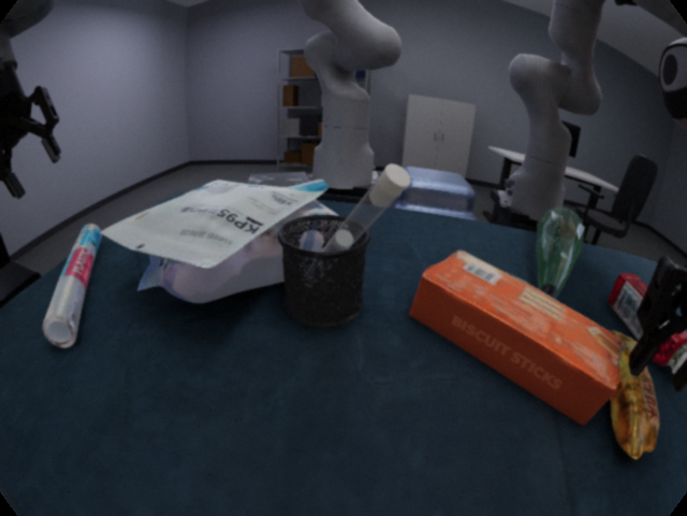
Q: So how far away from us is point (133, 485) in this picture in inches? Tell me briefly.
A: Point (133, 485) has a depth from the camera of 4.6 in.
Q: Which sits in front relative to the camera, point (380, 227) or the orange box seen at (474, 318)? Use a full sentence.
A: Looking at point (380, 227) and the orange box seen at (474, 318), the camera sits closer to the orange box seen at (474, 318).
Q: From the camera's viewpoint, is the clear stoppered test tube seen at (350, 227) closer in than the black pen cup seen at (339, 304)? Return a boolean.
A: True
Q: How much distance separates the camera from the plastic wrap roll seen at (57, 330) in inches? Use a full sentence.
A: From the look of it, the plastic wrap roll seen at (57, 330) is 8.0 in from the camera.
